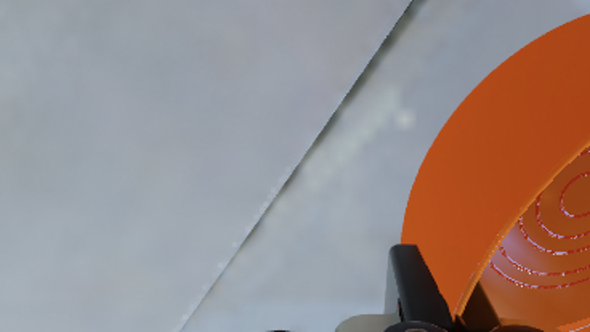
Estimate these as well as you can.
> Determine whether the point at 145,202 is located at a distance greater than 7.9 centimetres from the camera. Yes or no?
yes
> How far does the point at 188,214 lie from the point of view of this shot? Round it.
20 centimetres
> So how far away from us is the point at 206,71 in this picture? Round it.
18 centimetres
> How far does the point at 206,71 sit from the point at 156,251? Round it.
5 centimetres
